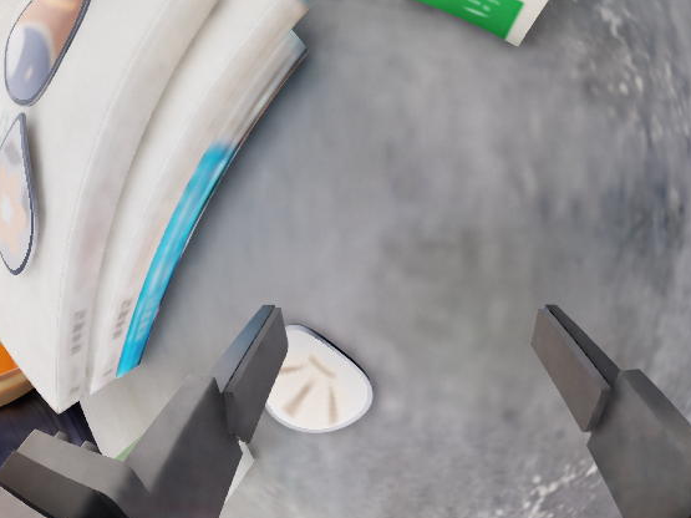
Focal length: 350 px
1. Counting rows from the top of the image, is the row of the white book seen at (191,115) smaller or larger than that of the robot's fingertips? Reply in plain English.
The row number is smaller for the white book seen at (191,115).
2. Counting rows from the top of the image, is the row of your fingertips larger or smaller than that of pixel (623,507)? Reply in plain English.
The row number is smaller for the fingertips.
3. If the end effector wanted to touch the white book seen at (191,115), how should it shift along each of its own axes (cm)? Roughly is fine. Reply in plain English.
The TCP reaches the white book seen at (191,115) after a tool-frame translation of 8 cm left, 7 cm up and 3 cm forward.
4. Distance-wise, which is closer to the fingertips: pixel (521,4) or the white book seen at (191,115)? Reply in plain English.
Out of pixel (521,4) and the white book seen at (191,115), the TCP is closer to the white book seen at (191,115).
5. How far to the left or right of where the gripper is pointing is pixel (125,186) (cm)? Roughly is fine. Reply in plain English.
To line the gripper up with pixel (125,186), it needs to move 12 cm left.
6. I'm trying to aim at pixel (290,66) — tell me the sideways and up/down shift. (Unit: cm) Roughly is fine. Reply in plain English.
The sideways and vertical offset from the gripper's axis to pixel (290,66) is 5 cm left and 10 cm up.
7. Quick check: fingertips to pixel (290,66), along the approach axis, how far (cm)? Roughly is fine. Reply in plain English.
The approach depth from the fingertips to pixel (290,66) is about 8 cm.
